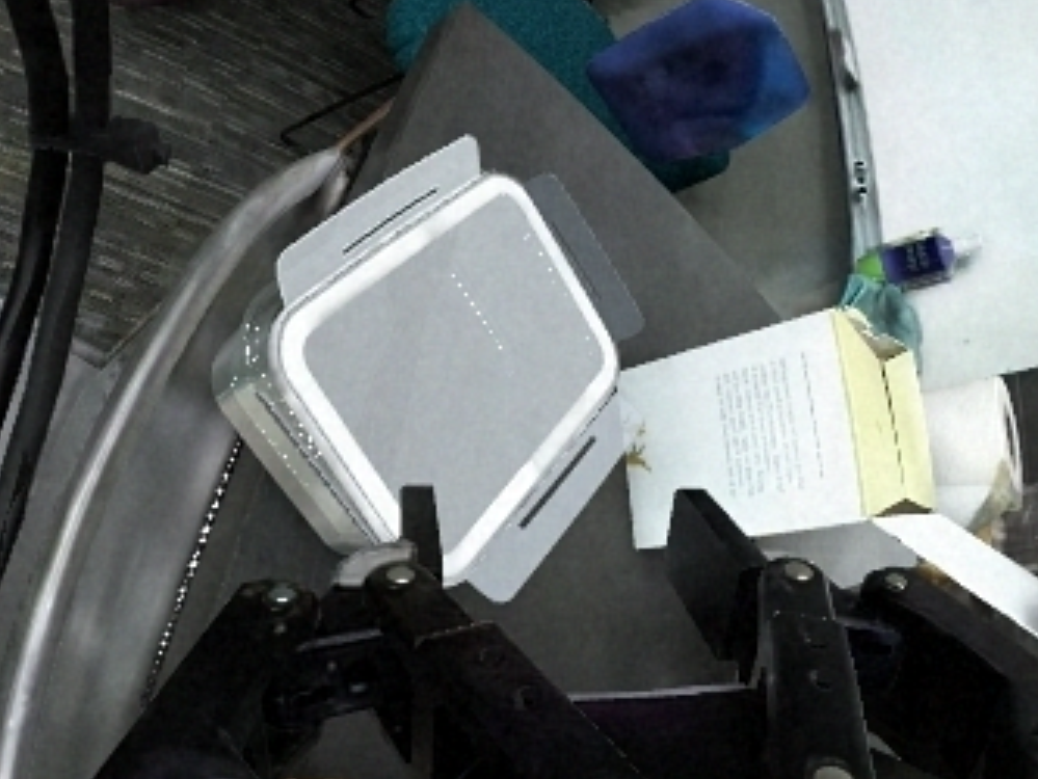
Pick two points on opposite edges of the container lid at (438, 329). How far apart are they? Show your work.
Actual size ≈ 16.2 cm
Endpoints: (346, 206), (576, 513)
Apparent size = √((576 - 346)² + (513 - 206)²) = 384 px
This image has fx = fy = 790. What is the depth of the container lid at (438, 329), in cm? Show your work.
Depth = focal length × actual size / apparent size = 790 × 16.2 / 384 = 33.3 cm
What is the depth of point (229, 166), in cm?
132.6
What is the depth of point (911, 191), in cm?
98.7
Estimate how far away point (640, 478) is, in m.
0.477
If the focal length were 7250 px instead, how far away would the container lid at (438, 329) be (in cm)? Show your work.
Depth = focal length × actual size / apparent size = 7250 × 16.2 / 384 = 305.9 cm
